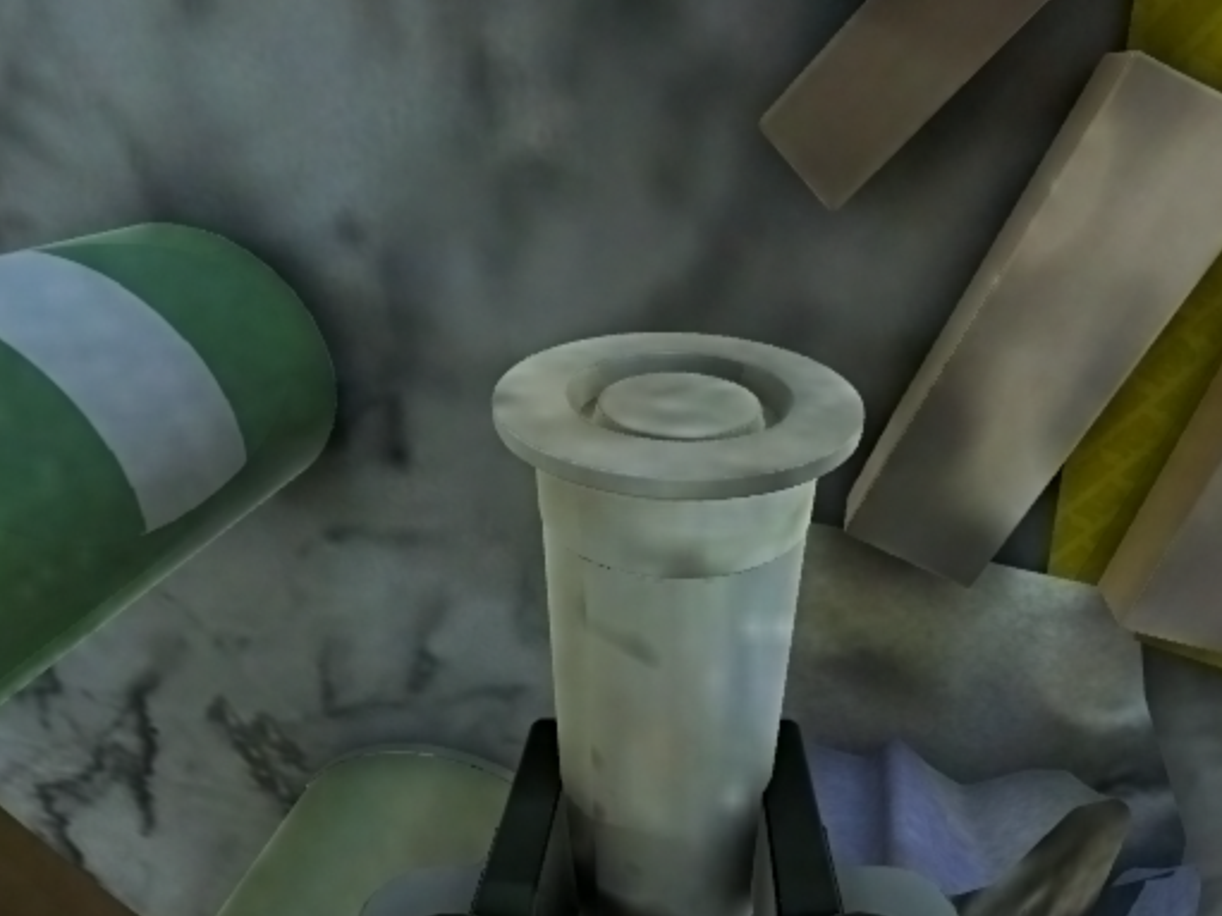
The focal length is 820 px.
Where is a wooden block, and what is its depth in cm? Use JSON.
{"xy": [1039, 376], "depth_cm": 12.2}
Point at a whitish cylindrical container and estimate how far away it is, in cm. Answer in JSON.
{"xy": [673, 795], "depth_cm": 9.0}
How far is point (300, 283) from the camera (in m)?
0.146
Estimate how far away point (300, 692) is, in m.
0.198
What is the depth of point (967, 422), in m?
0.127
